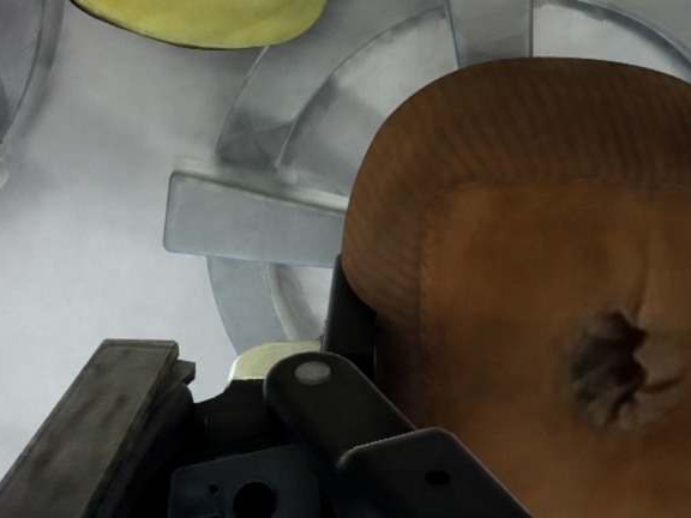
- please estimate depth for the spot at pixel (328, 452)
A) 2 cm
B) 11 cm
C) 5 cm
D) 23 cm
- B)
- Give me the range from the camera to the spot at pixel (338, 312).
A) 9 cm
B) 14 cm
C) 21 cm
- B)
- Any idea how far the spot at pixel (652, 477) is from the spot at pixel (428, 494)?
A) 6 cm
B) 10 cm
- A)
